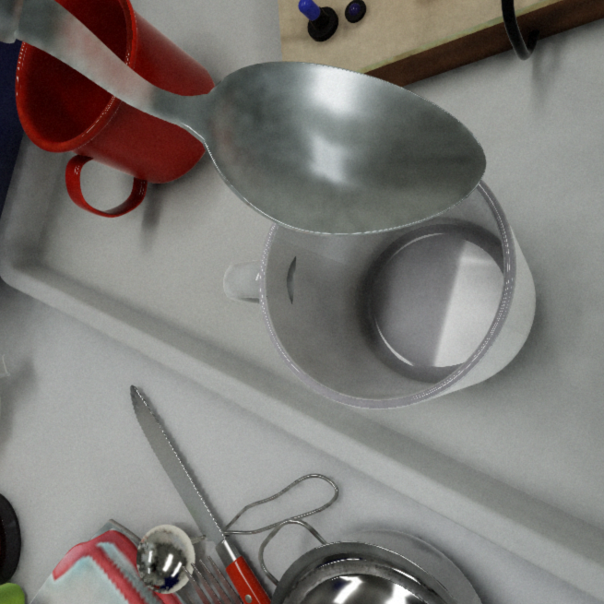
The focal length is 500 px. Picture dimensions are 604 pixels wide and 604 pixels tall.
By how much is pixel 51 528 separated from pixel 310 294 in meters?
0.295

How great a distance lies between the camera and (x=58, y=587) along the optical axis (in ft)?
0.992

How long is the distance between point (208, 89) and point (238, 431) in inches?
7.87

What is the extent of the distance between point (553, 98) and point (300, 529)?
0.241 m

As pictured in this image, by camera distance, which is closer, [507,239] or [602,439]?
[507,239]

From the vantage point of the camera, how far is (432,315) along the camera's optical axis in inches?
9.06

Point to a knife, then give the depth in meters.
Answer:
[166, 452], 0.305 meters

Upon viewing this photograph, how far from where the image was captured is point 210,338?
0.968ft

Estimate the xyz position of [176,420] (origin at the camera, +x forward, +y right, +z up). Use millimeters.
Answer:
(310, -79, -74)

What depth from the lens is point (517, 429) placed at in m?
0.216

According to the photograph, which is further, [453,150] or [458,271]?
[458,271]

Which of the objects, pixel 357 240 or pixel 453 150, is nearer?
pixel 453 150

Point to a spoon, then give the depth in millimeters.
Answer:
(293, 159), 114 millimeters

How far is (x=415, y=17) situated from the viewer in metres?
0.223

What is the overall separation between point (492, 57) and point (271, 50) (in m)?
0.125

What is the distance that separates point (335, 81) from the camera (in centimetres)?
11.8

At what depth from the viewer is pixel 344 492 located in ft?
0.837

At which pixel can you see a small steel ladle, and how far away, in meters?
(162, 551), 0.296 meters

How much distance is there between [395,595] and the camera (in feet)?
0.654

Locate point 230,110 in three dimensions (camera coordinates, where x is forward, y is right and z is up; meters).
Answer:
(0.108, -0.015, 0.041)
